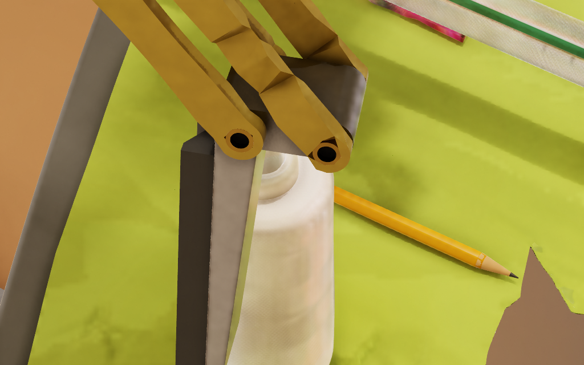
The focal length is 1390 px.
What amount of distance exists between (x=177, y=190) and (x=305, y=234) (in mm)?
159

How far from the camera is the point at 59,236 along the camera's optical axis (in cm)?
58.8

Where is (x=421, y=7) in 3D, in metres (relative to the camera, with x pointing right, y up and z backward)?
(0.058, 0.078, -0.620)

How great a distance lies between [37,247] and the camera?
58.3 cm

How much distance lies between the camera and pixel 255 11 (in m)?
0.69

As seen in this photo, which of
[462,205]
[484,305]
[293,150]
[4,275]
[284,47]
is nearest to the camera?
[293,150]

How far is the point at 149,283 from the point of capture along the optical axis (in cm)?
57.0

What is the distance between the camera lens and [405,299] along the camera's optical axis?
56.4 centimetres

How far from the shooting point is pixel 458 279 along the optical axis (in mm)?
574

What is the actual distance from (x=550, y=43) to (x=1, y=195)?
105.9 centimetres

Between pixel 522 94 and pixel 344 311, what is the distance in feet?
0.52

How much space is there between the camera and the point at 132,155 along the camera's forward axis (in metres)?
0.62

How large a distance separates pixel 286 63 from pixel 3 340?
0.939ft

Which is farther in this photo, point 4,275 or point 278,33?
point 4,275

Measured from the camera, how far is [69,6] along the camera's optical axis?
5.846 feet

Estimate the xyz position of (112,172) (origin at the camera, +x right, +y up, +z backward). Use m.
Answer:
(-0.079, 0.004, -0.610)

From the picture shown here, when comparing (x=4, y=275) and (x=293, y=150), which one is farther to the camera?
(x=4, y=275)
